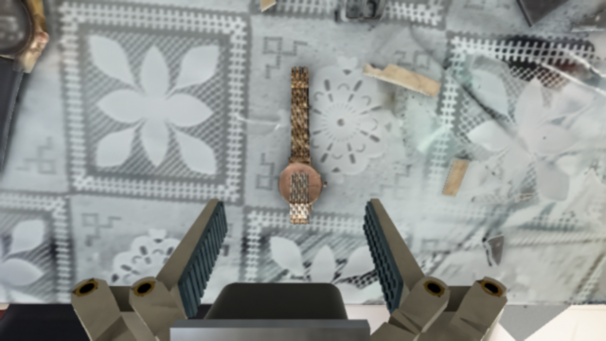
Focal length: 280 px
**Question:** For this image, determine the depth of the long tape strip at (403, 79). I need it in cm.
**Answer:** 20.0

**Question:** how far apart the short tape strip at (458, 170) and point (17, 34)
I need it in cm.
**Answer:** 32.1

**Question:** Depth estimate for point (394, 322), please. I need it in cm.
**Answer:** 8.0

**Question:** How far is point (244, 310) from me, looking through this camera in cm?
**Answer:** 4.5

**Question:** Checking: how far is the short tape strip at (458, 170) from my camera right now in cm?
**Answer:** 21.3

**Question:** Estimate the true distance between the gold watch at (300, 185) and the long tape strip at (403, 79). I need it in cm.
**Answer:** 10.6

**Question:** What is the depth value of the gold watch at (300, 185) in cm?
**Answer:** 18.9

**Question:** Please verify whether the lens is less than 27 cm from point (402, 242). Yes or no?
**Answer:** Yes.

